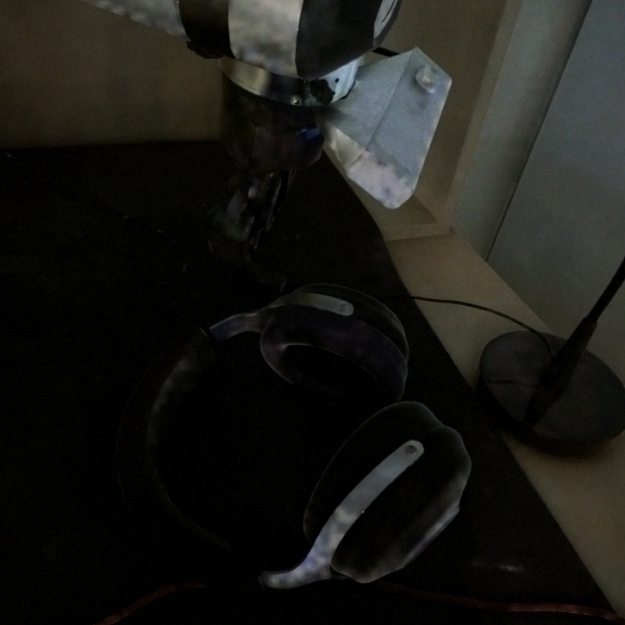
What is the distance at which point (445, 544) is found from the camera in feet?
1.159

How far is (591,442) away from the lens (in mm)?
405

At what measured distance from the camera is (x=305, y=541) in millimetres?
344

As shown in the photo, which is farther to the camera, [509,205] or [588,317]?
[509,205]

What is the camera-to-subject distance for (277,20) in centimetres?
18.4

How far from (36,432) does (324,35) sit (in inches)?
12.82

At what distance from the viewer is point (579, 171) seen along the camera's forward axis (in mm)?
872

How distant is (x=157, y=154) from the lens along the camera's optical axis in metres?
0.658

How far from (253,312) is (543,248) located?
729 mm

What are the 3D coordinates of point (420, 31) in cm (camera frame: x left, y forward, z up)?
(-11.7, 59.8, 30.4)

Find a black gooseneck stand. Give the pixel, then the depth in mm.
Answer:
[583,392], 442 mm

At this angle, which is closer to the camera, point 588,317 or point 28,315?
point 588,317

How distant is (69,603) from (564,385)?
1.224 feet

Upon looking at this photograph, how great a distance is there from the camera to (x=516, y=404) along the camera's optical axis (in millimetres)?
424

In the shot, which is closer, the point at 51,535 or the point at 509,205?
the point at 51,535

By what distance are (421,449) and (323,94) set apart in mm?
195

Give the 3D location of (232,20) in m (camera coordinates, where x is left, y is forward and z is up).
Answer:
(0.027, 0.189, 0.100)

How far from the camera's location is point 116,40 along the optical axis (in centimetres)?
59.5
